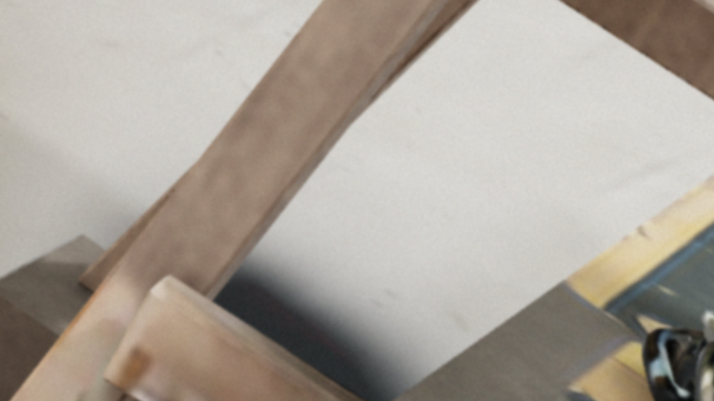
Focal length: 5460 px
[INFO] point <119, 304>–point <700, 22> distance (centimeters): 36
[INFO] point <119, 304> camera depth (centimeters): 240
[INFO] camera depth of point <180, 309> (centimeters): 235
[INFO] distance from point <71, 306> to point <168, 323> (centimeters): 37
[INFO] sensor-to-point <168, 323> distance (centimeters): 236
